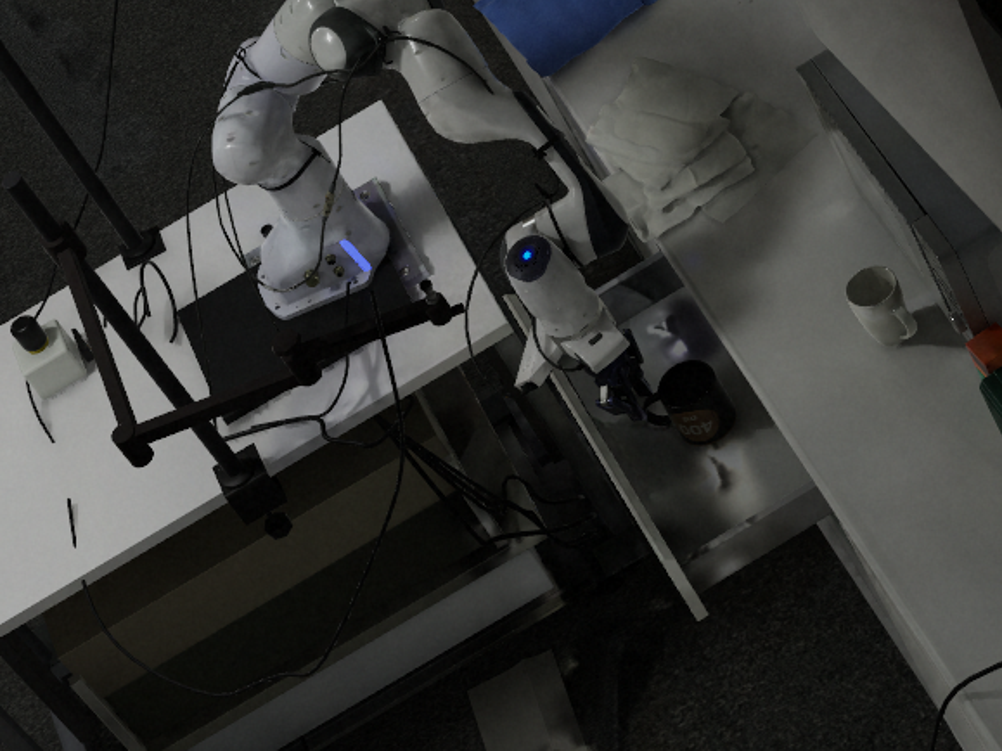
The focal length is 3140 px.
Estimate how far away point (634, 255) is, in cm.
575.1
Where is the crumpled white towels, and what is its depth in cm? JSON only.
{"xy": [663, 115], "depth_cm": 461.7}
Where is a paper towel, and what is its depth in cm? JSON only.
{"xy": [751, 128], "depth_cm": 454.7}
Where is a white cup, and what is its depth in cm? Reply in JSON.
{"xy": [886, 324], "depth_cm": 416.0}
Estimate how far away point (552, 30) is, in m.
4.842
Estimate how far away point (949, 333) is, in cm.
418.9
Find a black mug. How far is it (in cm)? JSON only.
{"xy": [696, 383], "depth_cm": 445.7}
